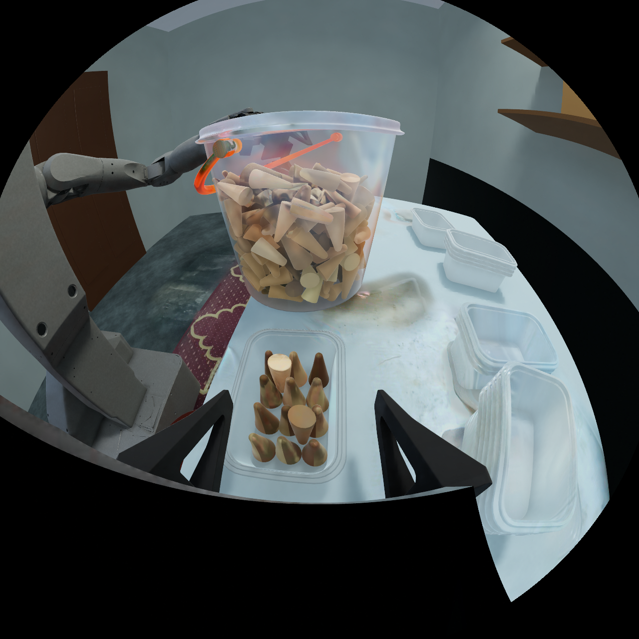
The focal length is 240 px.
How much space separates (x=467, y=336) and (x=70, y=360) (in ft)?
2.538

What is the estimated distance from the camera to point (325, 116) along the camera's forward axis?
10.9cm

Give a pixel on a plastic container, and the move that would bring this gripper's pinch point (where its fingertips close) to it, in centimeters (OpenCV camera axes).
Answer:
(433, 235), offset (21.1, -19.3, 23.7)

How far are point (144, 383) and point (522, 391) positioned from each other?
98.7 centimetres

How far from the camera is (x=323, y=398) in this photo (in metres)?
0.165

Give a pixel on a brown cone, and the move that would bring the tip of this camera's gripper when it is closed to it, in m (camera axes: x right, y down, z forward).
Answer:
[301,428], offset (0.000, 0.018, 0.001)

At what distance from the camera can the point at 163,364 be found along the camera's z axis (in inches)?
29.29

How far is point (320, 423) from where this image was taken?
148 mm

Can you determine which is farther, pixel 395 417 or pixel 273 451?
pixel 273 451

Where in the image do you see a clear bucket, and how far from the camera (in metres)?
[318,173], 0.143 metres

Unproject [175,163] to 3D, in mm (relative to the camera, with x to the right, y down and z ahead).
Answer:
(-456, -494, 532)

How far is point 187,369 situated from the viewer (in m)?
0.795

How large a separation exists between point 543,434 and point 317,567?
0.668 ft

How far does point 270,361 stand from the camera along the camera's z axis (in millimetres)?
165

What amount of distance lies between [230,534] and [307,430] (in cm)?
13.0

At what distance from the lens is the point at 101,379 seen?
452mm

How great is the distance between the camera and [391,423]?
9.6cm

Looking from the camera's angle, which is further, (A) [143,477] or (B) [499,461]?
(B) [499,461]

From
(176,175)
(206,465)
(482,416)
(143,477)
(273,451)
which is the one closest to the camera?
(143,477)

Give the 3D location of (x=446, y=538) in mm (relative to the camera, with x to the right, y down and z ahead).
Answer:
(10, 17, 11)
